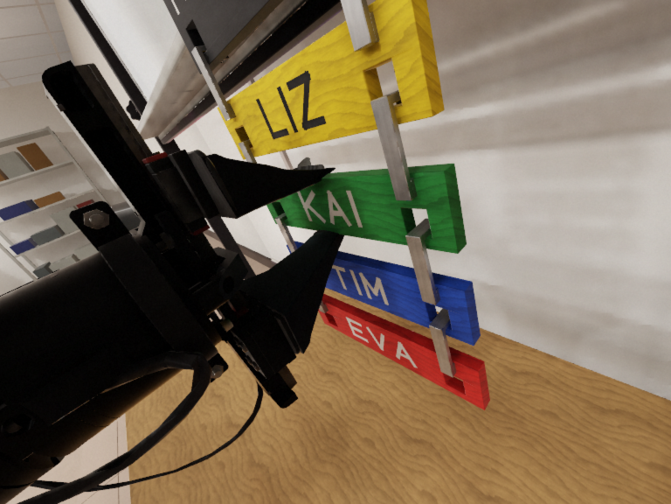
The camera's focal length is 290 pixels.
camera range gap the red slat located at (431,356) over the green slat located at (388,192) (millimeters):
49
sensor-to-blue slat located at (399,300) distance (millimeters):
167
depth reading for the yellow slat located at (308,106) (millimeters):
134
nearest pick (the spot at pixel (335,381), the spot at pixel (134,313)):
spot at pixel (134,313)
farther of the spot at pixel (648,426) and the spot at pixel (581,255):
spot at pixel (581,255)
